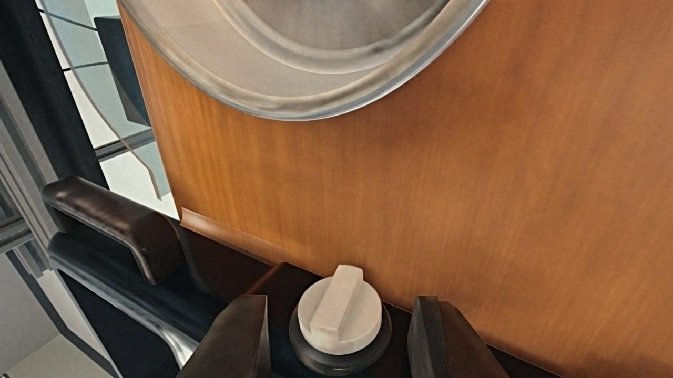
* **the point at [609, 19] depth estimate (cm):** 6.1
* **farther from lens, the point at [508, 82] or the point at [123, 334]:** point at [123, 334]
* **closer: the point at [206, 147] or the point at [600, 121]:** point at [600, 121]
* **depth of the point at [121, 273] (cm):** 14.6
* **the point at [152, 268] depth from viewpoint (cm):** 13.5
